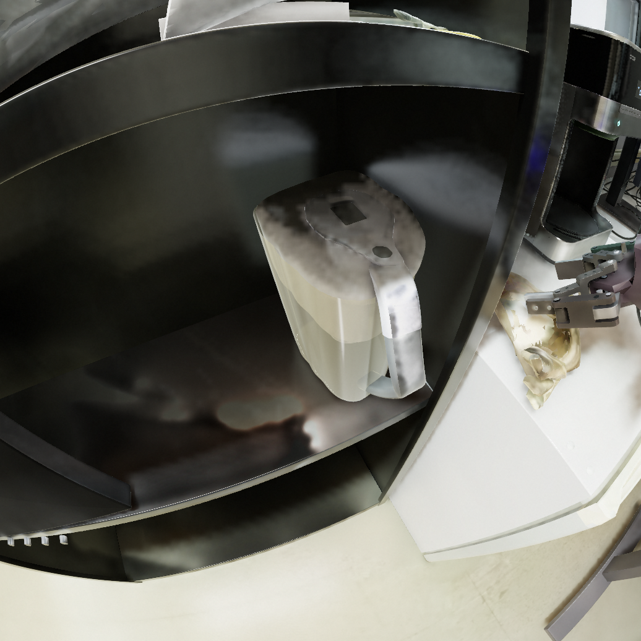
1. Nearer to camera: the pitcher lid at (331, 215), or point (326, 53)?
point (326, 53)
2. Determine whether point (571, 86) is positioned farther from the camera than point (619, 84). Yes or no?
Yes
3. Depth reading at point (143, 426)? (Unit: millimetres) Leave out the unit.
424
4. i need the depth for point (286, 154)
(Unit: millimetres) Leave out the unit.
413
5. Depth check: which is nearer the camera, point (70, 112) or point (239, 471)?
point (70, 112)
